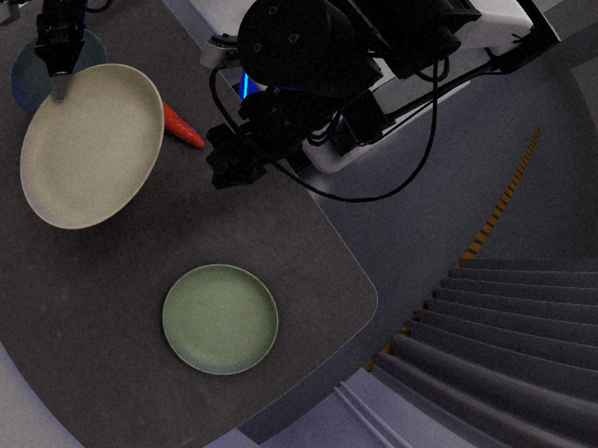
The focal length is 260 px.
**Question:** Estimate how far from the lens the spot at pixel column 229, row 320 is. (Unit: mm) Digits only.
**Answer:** 426

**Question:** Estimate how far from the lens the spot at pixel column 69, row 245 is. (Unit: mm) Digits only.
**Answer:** 356

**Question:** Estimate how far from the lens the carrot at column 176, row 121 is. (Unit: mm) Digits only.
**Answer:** 405

